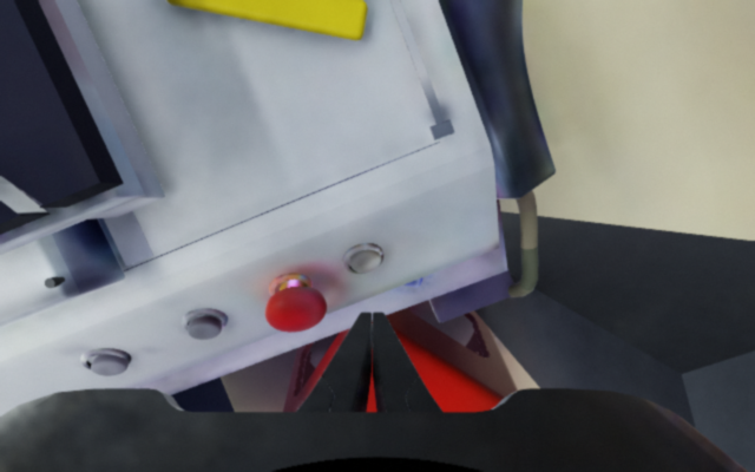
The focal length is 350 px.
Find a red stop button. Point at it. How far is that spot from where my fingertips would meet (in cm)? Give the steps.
Where the fingertips would meet: pixel (371, 322), depth: about 13.0 cm
Red stop button: pixel (280, 309), depth: about 15.3 cm
Forward = object depth - fingertip depth = 15.3 - 13.0 = 2.3 cm
Right of the fingertips: about -4.0 cm
Down from the fingertips: about 0.0 cm
Straight-line distance = sqrt(forward^2 + right^2 + down^2) = sqrt(2.3^2 + (-4.0)^2 + 0.0^2) = 4.6 cm
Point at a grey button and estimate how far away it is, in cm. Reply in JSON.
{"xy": [100, 367], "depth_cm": 17.0}
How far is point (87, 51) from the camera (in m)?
0.130
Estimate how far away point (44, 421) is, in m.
0.017
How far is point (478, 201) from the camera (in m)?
0.162
